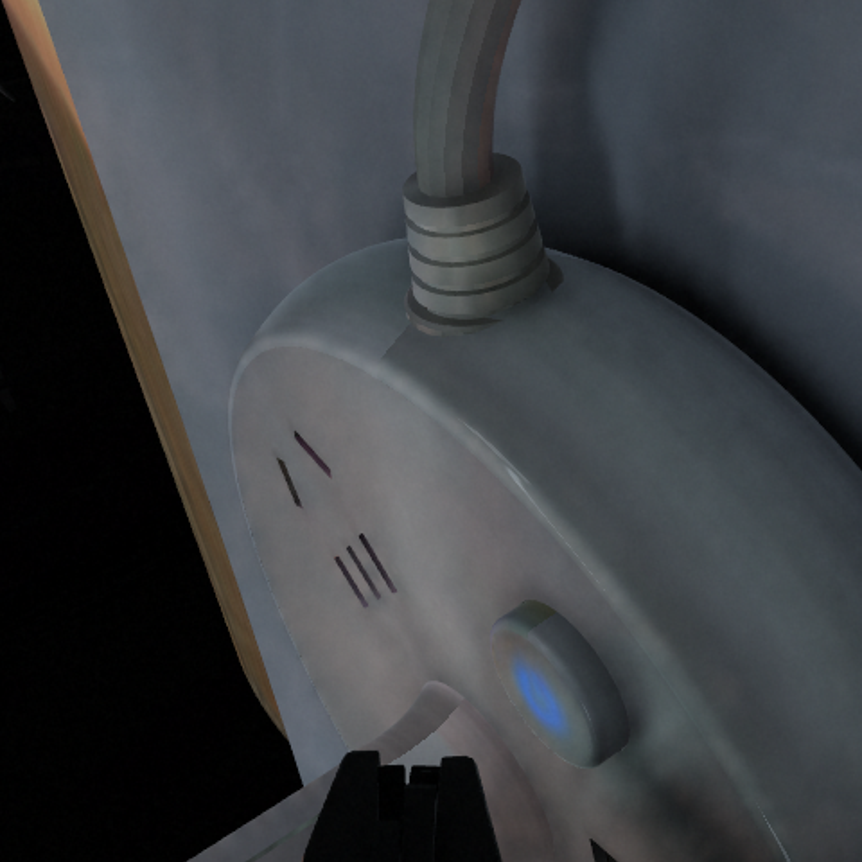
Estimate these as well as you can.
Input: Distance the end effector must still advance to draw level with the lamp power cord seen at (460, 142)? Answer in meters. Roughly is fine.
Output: 0.03 meters.
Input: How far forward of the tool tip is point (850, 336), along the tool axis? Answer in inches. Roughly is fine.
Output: 1 inch.
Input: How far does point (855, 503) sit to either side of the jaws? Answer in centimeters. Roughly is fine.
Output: 4 centimeters to the right.
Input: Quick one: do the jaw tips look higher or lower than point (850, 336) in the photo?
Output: In the photo, the jaw tips appear lower than point (850, 336).
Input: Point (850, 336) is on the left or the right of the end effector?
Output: Right.
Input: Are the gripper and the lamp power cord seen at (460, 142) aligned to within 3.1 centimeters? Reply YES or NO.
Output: NO.
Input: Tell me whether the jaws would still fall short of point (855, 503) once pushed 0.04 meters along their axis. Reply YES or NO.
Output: NO.
